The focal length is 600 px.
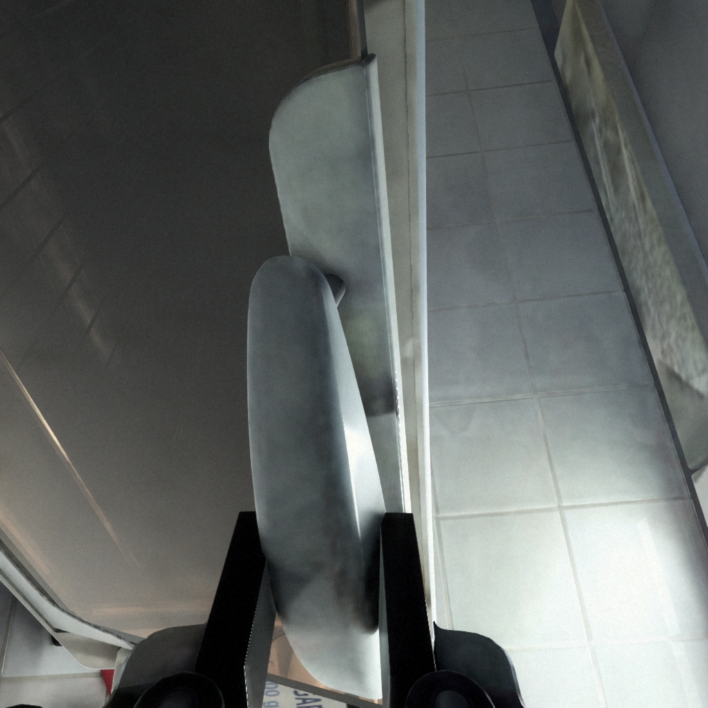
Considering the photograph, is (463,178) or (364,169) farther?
(463,178)

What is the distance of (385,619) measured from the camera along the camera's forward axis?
97 millimetres

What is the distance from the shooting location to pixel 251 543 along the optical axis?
109 millimetres

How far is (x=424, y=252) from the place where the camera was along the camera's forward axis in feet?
0.498

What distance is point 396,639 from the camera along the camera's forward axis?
0.090 m

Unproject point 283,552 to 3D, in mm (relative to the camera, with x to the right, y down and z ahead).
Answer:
(-12, 34, 103)

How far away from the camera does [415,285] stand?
0.156 metres

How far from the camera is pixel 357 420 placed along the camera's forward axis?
98 mm

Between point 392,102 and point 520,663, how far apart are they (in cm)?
49.2

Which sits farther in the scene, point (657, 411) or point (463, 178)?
point (463, 178)

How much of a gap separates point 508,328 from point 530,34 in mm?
480

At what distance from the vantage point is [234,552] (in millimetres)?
108

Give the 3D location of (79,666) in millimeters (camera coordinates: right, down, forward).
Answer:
(-158, 179, 341)

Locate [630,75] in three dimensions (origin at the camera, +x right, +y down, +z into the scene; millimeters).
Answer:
(295, -297, 634)

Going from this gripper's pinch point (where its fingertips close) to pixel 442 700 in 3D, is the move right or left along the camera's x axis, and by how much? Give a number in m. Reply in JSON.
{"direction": "right", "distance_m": 0.017}

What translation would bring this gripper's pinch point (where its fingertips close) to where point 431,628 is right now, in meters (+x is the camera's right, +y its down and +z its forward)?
(0.042, 0.090, 0.161)

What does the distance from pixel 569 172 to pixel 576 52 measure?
138mm

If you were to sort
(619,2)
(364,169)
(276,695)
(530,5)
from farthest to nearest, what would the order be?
(530,5) → (619,2) → (276,695) → (364,169)

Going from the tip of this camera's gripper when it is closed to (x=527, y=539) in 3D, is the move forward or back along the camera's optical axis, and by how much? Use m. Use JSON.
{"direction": "forward", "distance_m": 0.409}

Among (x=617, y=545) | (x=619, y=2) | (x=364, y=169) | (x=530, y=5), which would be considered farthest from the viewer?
(x=530, y=5)

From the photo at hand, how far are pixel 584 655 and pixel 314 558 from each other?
0.482 m

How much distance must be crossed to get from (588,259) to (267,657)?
637 mm

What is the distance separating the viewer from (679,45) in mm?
532

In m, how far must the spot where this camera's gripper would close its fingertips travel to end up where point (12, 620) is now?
0.247

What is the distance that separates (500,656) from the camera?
91 mm

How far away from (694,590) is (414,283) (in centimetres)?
49.0

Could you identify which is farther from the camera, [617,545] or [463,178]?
[463,178]
